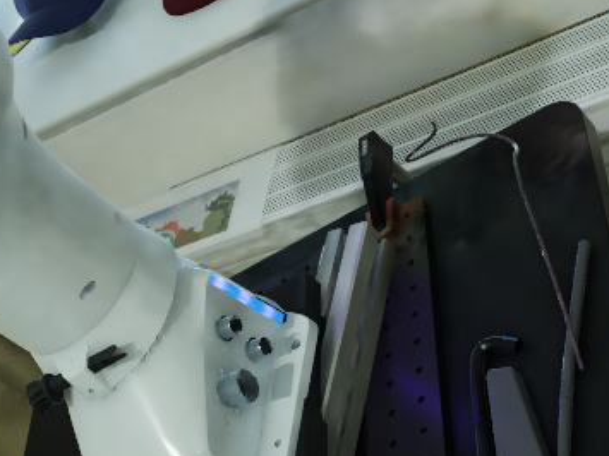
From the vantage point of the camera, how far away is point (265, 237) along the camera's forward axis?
1383mm

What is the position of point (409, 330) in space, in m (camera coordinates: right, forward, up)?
(0.076, 0.894, -0.075)

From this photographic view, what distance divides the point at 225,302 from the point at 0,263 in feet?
0.536

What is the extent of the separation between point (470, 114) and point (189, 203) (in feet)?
1.332

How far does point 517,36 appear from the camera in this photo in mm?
1252

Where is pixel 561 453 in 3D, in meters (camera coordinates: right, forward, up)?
(0.158, 0.749, -0.139)

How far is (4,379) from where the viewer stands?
2.046 m

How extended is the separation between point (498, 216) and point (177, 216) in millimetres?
645

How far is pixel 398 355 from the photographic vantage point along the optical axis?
886 mm

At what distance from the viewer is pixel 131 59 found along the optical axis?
4.643 ft

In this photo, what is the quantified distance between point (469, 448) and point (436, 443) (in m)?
0.022

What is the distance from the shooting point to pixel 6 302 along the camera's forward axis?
76.3cm

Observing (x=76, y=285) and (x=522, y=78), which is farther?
(x=522, y=78)

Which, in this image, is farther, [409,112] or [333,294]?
[409,112]

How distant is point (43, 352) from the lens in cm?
80.3

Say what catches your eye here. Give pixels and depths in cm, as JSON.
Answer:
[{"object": "navy cap", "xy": [42, 6], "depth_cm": 152.3}]

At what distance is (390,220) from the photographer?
37.75 inches

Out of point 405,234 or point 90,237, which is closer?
point 90,237
